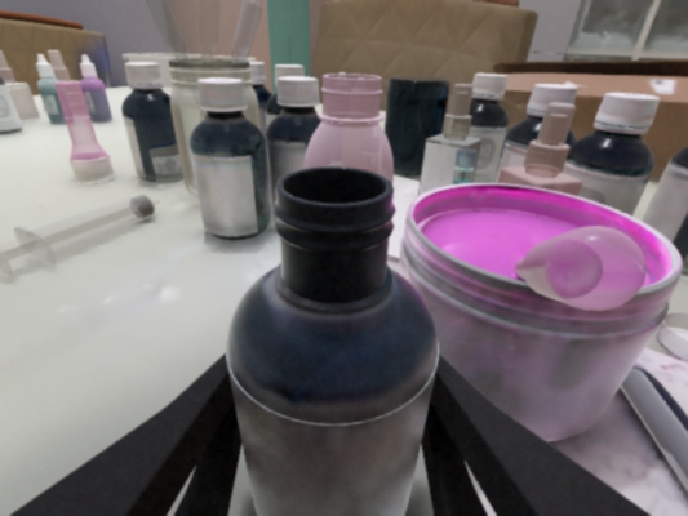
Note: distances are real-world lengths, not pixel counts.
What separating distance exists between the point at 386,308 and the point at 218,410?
4.3 centimetres

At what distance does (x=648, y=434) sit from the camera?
141mm

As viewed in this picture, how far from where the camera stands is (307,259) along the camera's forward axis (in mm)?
67

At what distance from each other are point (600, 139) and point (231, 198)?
230 millimetres

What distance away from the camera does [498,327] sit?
112 millimetres

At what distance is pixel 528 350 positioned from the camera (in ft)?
0.37

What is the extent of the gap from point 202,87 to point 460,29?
0.67 metres

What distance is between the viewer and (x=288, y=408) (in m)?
0.07

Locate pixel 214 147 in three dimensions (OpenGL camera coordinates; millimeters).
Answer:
(-78, 67, -225)

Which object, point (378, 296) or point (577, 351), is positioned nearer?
point (378, 296)

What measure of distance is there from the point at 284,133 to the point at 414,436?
214 mm

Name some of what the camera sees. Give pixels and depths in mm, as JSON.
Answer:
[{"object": "dark bottle", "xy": [342, 405], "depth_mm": 67}, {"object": "clear syringe", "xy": [8, 252], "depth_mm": 211}, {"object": "pink pipette", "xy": [590, 268], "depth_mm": 58}]

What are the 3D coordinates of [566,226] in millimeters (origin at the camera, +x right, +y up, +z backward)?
(100, 14, -169)

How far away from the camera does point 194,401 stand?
0.241 feet

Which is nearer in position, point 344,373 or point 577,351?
point 344,373

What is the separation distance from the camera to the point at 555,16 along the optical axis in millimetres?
1291

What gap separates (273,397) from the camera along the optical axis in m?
0.07

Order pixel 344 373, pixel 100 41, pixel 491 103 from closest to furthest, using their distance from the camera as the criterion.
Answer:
pixel 344 373 → pixel 491 103 → pixel 100 41
